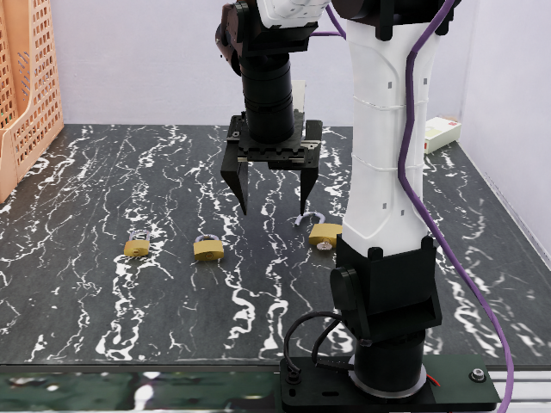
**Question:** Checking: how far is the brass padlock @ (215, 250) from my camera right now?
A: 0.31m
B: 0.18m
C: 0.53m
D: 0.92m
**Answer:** D

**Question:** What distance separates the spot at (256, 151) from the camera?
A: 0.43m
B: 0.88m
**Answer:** B

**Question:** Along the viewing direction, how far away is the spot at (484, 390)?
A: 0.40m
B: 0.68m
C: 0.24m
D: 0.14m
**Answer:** B

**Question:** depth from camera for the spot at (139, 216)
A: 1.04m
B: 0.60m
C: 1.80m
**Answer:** A

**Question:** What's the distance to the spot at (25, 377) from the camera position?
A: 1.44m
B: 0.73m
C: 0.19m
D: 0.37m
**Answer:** B

